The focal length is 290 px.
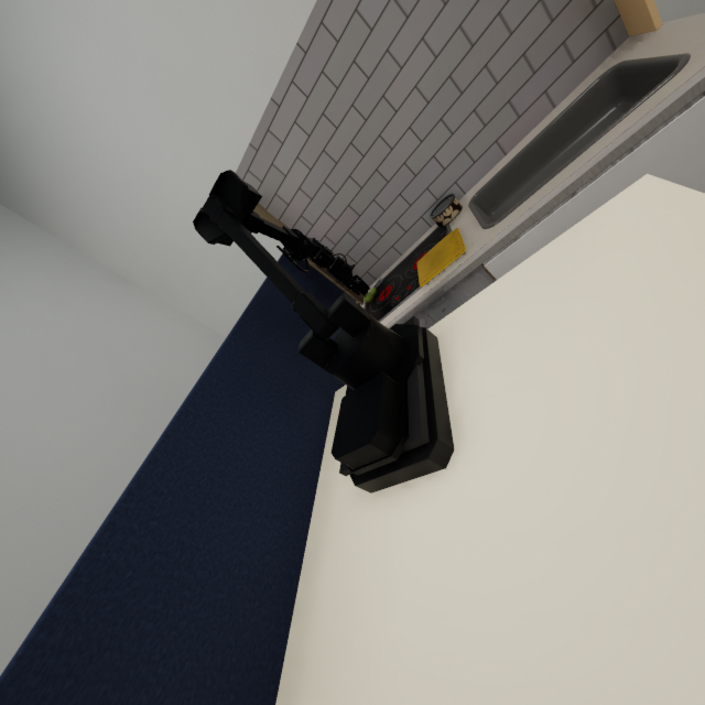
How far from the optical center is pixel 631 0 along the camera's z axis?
1.446 ft

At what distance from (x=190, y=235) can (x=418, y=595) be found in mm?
1431

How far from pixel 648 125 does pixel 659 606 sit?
50.4 centimetres

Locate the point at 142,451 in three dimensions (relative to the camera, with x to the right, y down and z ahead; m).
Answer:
(-0.800, 0.376, 1.103)

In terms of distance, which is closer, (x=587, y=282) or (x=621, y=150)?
(x=587, y=282)

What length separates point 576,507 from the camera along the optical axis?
208mm

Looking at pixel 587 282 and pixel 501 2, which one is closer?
pixel 587 282

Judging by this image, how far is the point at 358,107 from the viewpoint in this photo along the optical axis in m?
0.589

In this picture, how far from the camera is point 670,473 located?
0.181m

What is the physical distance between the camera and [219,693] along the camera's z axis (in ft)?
0.989

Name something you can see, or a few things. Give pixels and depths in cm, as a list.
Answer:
- yellow cloth (453,240): 57.4 cm
- can (447,207): 63.0 cm

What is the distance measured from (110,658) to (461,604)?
325 mm

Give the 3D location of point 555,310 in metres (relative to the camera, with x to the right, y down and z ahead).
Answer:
(0.219, -0.046, 0.311)

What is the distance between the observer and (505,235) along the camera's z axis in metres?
0.461

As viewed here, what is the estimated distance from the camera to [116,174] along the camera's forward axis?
110.6 centimetres

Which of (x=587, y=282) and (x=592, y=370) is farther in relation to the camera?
(x=587, y=282)

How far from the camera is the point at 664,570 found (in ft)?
0.533

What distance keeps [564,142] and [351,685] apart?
854 mm
